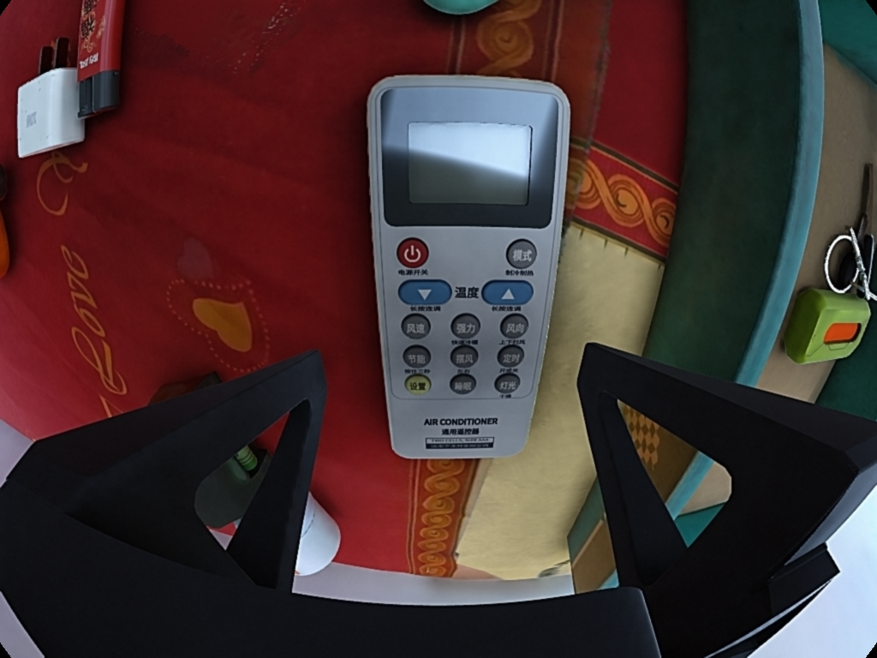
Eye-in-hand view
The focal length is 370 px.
Set the gripper width for the remote control: how wide is it?
Options: 3.4 centimetres | 5.3 centimetres
-> 5.3 centimetres
Taking depth into account, what's the distance between the red lighter located at (101, 85) and the white plug charger located at (68, 133)?
Options: 4.3 centimetres | 2.5 centimetres | 1.4 centimetres
-> 2.5 centimetres
